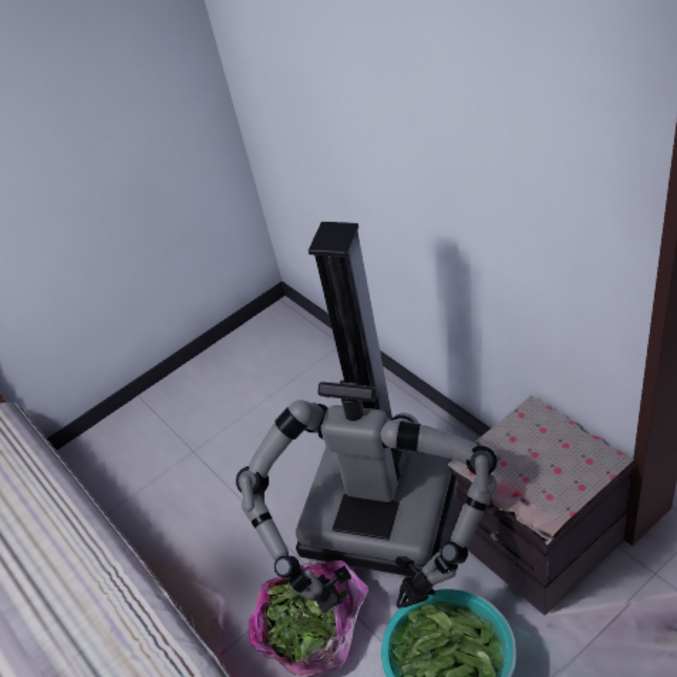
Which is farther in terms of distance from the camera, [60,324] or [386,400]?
[60,324]

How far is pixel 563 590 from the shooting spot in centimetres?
281.9

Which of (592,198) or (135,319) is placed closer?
(592,198)

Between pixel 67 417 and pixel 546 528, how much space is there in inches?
81.54

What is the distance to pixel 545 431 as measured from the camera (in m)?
2.78

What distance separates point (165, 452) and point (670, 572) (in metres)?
1.95

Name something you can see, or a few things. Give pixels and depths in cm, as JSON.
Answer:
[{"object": "teal plastic bowl", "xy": [472, 617], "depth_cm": 271.7}, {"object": "dark nightstand drawer", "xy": [525, 551], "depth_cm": 267.7}]

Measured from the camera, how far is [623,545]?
9.691ft

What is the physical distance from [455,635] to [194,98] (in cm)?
212.5

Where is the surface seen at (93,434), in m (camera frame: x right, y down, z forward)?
(-1.043, 0.408, 3.712)

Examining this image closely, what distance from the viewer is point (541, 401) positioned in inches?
112.95

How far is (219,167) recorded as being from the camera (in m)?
3.56

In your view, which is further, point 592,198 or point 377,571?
point 377,571

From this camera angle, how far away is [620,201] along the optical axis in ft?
6.96

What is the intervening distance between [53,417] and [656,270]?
247.0cm

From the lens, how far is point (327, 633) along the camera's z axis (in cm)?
282.5

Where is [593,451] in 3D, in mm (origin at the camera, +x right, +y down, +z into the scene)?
(781, 347, 2700)

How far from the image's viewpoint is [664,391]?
2.45 metres
